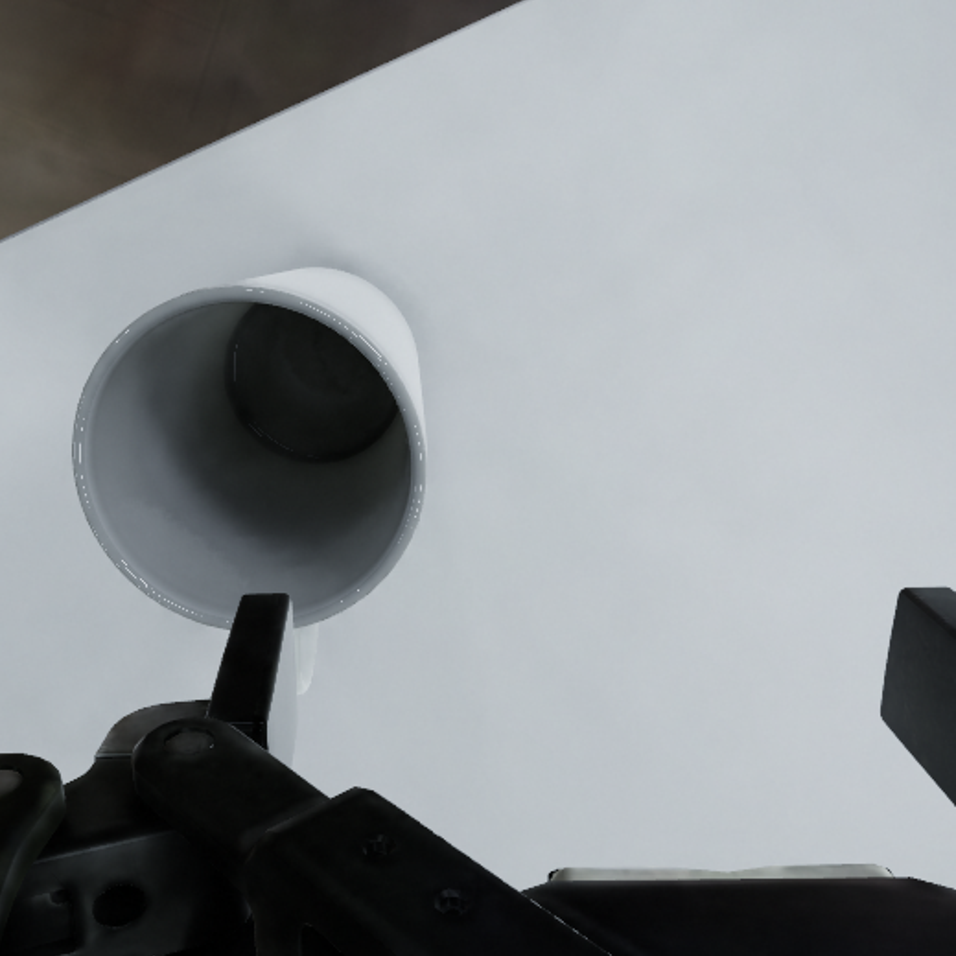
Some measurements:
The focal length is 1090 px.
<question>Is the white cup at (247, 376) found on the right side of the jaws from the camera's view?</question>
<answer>No</answer>
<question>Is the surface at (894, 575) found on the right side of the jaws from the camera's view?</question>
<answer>Yes</answer>
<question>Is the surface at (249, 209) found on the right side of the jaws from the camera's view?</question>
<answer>No</answer>
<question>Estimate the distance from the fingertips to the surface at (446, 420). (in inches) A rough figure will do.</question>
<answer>About 8in.</answer>
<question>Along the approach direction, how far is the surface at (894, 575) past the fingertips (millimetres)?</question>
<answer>197mm forward.</answer>
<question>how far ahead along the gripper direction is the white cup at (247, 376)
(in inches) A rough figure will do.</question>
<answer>Something like 8in.</answer>
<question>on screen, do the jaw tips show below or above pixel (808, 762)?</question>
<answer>The jaw tips appear above pixel (808, 762) in the picture.</answer>
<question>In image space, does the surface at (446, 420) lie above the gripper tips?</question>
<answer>Yes.</answer>
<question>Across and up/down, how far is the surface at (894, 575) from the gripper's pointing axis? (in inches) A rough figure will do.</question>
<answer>It's 6in right and 3in down.</answer>
